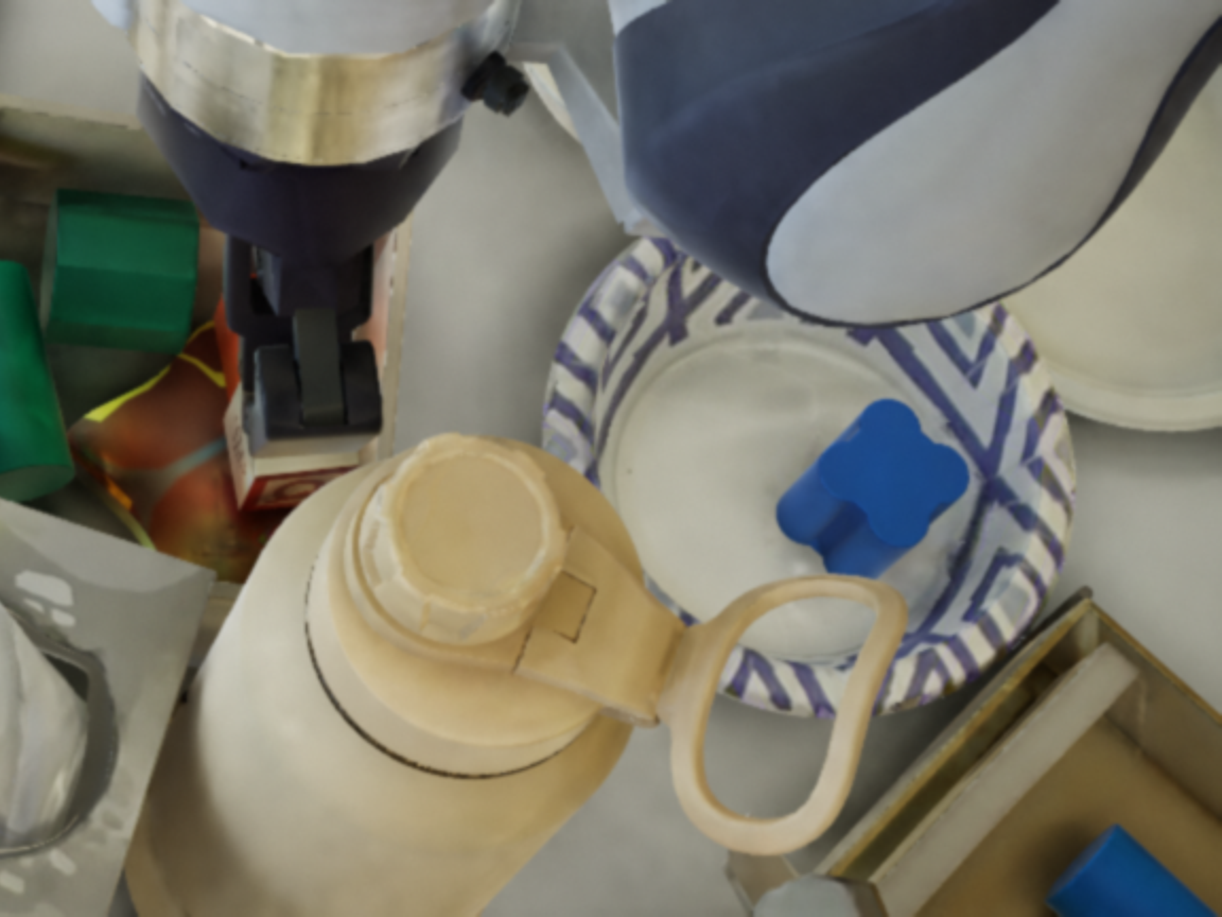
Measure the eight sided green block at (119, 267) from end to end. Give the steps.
Physical size ≈ 4.1 cm
Edge pixels: (113, 347), (126, 195)
Size in the image = √((126 - 113)² + (347 - 195)²) = 153 px
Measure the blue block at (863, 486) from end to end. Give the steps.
Physical size ≈ 3.5 cm
Edge pixels: (825, 450), (920, 541)
Size in the image = √((920 - 825)² + (541 - 450)²) = 132 px
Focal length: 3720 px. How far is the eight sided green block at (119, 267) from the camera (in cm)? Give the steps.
Depth = focal length × physical size / size in the image = 3720 × 4.1 / 153 = 99.7 cm
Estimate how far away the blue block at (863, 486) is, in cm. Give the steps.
Depth = focal length × physical size / size in the image = 3720 × 3.5 / 132 = 98.6 cm
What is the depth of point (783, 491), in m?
1.049
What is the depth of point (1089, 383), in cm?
106.9
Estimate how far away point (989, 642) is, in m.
1.007
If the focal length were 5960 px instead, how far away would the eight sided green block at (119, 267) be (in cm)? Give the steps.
Depth = focal length × physical size / size in the image = 5960 × 4.1 / 153 = 159.7 cm
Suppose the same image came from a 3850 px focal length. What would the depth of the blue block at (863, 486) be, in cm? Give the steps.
Depth = focal length × physical size / size in the image = 3850 × 3.5 / 132 = 102.1 cm
